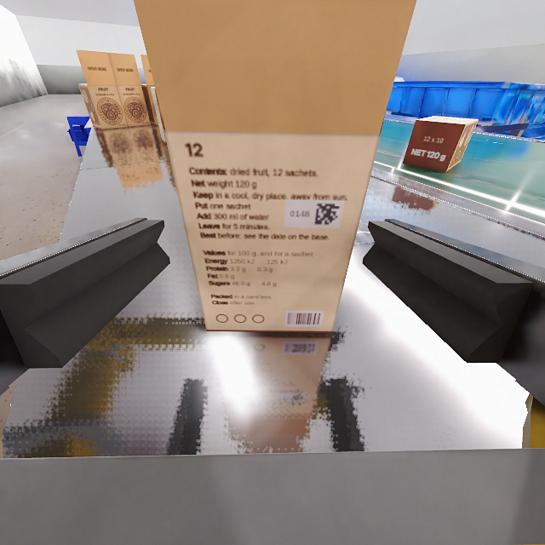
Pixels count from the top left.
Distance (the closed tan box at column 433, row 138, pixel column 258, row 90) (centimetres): 46.5
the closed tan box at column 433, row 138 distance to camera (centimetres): 41.7
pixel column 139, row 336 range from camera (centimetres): 14.4
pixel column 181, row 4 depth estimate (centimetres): 6.4
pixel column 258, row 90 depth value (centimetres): 7.6
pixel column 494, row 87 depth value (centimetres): 84.8
